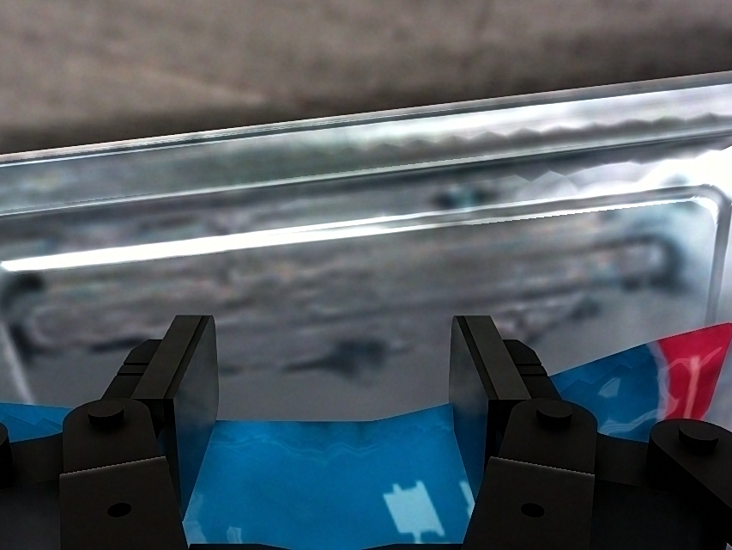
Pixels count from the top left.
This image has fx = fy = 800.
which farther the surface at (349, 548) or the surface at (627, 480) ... surface at (349, 548)
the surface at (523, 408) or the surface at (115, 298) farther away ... surface at (115, 298)
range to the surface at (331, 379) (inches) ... 8.6
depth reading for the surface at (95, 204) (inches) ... 7.2
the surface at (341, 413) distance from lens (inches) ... 8.8
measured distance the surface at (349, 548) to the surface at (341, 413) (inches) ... 2.9
